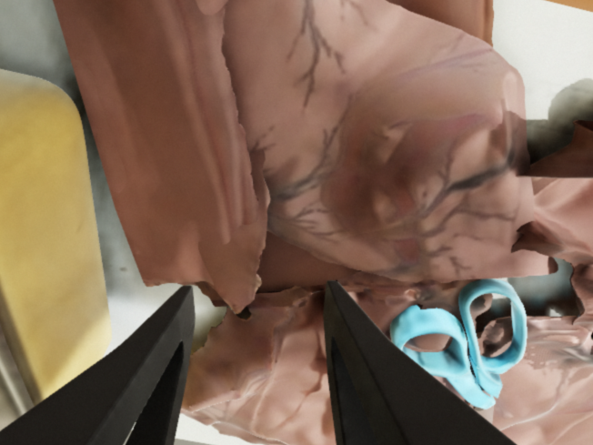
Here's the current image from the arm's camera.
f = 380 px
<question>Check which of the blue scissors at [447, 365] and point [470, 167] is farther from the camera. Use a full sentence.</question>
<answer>Checking the blue scissors at [447, 365] against point [470, 167], the farther from the camera turns out to be the blue scissors at [447, 365].</answer>
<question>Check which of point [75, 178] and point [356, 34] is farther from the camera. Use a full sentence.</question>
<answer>Checking point [75, 178] against point [356, 34], the farther from the camera turns out to be point [75, 178].</answer>
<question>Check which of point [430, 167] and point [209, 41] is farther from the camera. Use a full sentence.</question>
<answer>Checking point [430, 167] against point [209, 41], the farther from the camera turns out to be point [430, 167].</answer>
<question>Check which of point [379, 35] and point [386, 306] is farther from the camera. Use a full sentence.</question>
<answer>Checking point [379, 35] against point [386, 306], the farther from the camera turns out to be point [386, 306].</answer>
